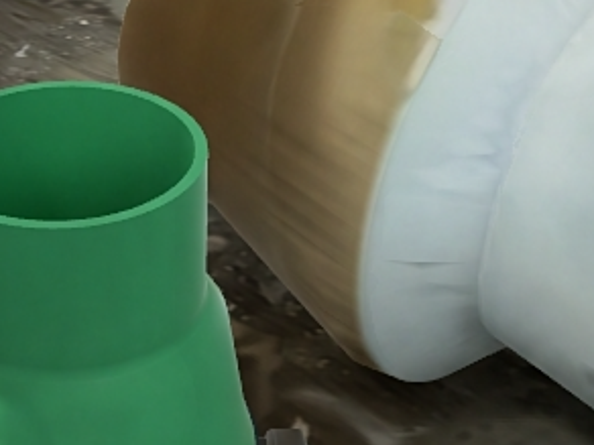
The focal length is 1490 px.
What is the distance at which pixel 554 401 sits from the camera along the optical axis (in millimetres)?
243

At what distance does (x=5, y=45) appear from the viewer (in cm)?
34.6

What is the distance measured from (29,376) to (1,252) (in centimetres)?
1.4

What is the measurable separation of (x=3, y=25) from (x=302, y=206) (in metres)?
0.169

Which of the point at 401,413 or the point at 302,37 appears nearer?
the point at 302,37

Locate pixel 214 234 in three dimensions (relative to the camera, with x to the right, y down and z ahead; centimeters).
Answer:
(-1.5, 0.2, 28.0)

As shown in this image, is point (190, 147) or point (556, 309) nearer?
point (190, 147)

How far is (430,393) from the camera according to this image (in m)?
0.243

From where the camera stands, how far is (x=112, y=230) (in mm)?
133

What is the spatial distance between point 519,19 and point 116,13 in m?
0.181

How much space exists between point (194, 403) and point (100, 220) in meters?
0.024

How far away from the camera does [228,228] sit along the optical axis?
282 mm

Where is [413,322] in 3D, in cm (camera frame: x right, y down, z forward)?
(1.6, 1.4, 21.3)

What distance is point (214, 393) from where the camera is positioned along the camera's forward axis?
15.0 cm

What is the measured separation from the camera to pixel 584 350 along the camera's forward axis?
0.650 ft

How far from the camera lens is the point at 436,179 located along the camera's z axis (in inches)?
7.86

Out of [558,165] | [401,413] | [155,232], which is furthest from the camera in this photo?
[401,413]
